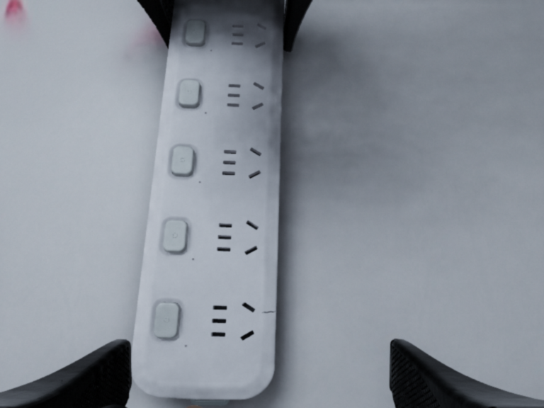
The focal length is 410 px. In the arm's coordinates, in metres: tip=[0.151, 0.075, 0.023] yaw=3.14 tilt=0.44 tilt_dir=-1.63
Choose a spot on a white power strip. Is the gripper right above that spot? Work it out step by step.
White power strip: at (224, 61)
Where the gripper would land: (260, 359)
Offset right in the image ≈ -0.022 m
Offset up in the image ≈ 0.167 m
Image right, in the arm's axes = (cos(yaw), sin(yaw)) = (cos(3.14), sin(3.14)) = (-1.000, 0.002)
Image up, in the arm's axes = (-sin(yaw), cos(yaw)) = (-0.002, -1.000)
Move = offset right × image right + offset up × image up = -0.022 × (-1.000, 0.002) + 0.167 × (-0.002, -1.000) = (0.022, -0.167) m
Goal = tip + move = (0.151, 0.075) + (0.022, -0.167) = (0.173, -0.092) m
Length of the move = √(0.022² + (-0.167)²) = 0.168 m
Lined up (within 0.02 m)? 0.168 ≥ 0.02, so no
